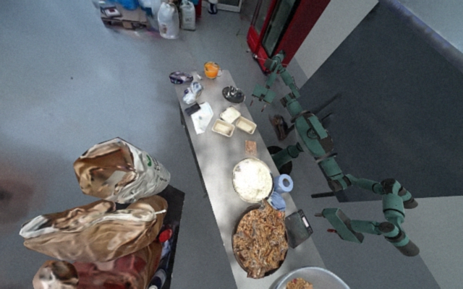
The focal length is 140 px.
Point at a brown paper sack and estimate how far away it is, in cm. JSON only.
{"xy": [85, 228], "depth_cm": 60.5}
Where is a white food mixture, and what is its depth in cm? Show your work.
Position in the image: (257, 187)
Edge pixels: (234, 172), (271, 190)
Apparent size = sqrt((271 - 234)**2 + (190 - 172)**2) = 41 px
Real size ~ 29.2 cm
Distance = focal length * real size / apparent size = 140 * 29.2 / 41 = 99.7 cm
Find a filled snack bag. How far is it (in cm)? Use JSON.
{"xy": [270, 214], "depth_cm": 80.7}
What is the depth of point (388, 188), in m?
0.646
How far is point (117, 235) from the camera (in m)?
0.659
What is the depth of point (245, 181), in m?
0.954
